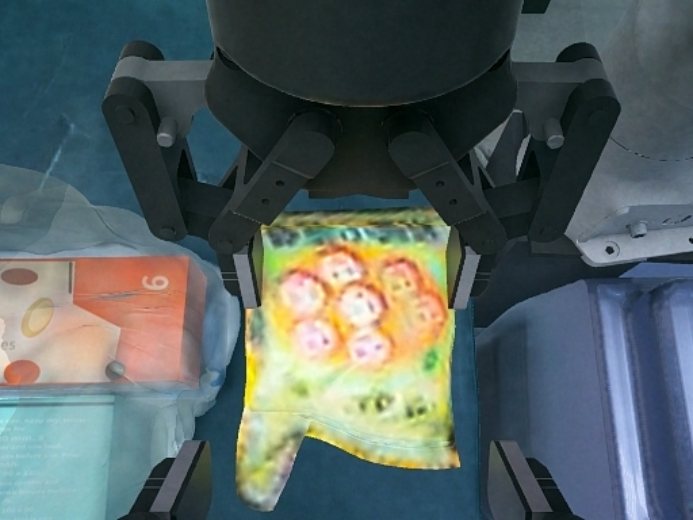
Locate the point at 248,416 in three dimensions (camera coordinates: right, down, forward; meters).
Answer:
(-0.036, 0.058, 0.228)

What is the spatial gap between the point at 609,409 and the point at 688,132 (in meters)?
0.29

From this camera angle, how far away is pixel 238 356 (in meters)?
0.56

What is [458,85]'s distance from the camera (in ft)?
0.44

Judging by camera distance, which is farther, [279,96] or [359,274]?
[359,274]

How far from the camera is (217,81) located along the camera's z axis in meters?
0.16

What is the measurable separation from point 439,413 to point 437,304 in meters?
0.04

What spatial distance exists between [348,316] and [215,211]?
0.211ft

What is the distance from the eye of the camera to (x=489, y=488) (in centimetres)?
18.8

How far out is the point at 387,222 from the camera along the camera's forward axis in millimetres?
256

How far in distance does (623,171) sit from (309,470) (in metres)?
0.35

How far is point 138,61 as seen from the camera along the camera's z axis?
0.17 m

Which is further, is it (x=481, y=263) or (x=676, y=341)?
(x=676, y=341)

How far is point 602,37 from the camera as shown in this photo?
1.54m

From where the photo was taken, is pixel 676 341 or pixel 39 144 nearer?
pixel 676 341

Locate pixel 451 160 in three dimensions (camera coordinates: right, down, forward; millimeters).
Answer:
(29, -28, 172)

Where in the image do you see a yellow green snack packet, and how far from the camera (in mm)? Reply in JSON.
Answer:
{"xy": [370, 379], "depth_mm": 225}

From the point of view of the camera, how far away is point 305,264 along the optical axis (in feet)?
0.79
